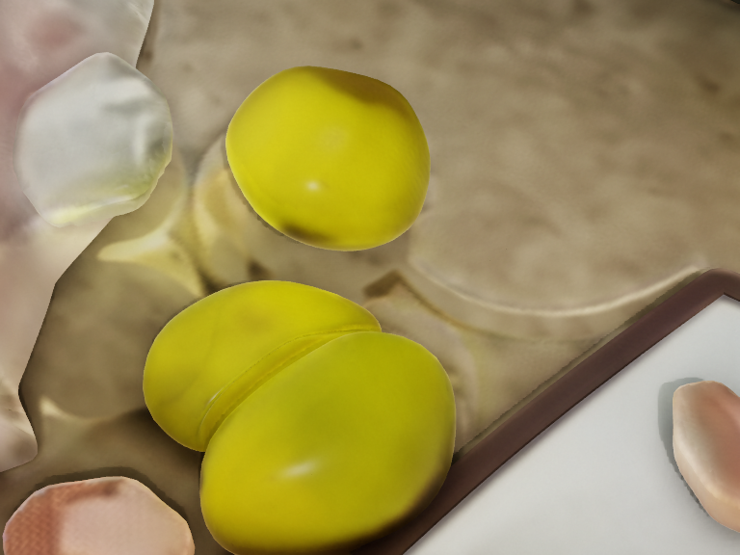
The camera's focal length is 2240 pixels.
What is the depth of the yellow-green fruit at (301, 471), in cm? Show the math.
Physical span: about 6.1 cm
Endpoints: (208, 528), (450, 383)
Span in pixels = sqrt((450 - 208)^2 + (528 - 383)^2) = 282 px
Depth = focal length * physical span / span in pixels = 2240 * 6.1 / 282 = 48.5 cm
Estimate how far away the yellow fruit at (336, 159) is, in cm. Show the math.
Physical span: about 4.7 cm
Endpoints: (225, 138), (429, 178)
Span in pixels = sqrt((429 - 225)^2 + (178 - 138)^2) = 208 px
Depth = focal length * physical span / span in pixels = 2240 * 4.7 / 208 = 50.6 cm
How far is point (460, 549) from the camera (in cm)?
45.4
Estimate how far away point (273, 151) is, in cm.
49.3
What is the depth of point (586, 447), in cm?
47.4
